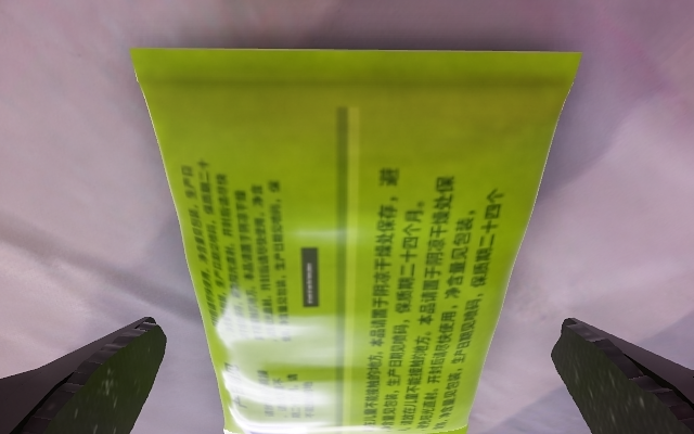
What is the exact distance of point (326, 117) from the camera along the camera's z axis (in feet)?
0.246

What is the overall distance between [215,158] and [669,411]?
74 millimetres

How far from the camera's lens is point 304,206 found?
0.258 ft

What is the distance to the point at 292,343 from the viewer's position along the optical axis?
0.098 m

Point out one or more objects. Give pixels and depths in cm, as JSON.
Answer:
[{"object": "green packet", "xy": [316, 191], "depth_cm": 7.7}]

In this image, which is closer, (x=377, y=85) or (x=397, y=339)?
(x=377, y=85)

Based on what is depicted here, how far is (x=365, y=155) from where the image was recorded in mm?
76

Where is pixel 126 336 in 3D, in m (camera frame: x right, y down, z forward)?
(-0.039, 0.021, 0.086)

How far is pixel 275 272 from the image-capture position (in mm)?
86

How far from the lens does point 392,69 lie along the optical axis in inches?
2.97

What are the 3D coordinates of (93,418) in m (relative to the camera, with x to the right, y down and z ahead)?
(-0.038, 0.030, 0.072)

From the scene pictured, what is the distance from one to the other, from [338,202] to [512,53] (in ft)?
0.116

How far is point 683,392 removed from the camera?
66 mm

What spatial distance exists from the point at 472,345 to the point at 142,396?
0.215ft

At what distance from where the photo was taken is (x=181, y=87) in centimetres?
7.5

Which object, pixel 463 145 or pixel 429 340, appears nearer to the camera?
pixel 463 145
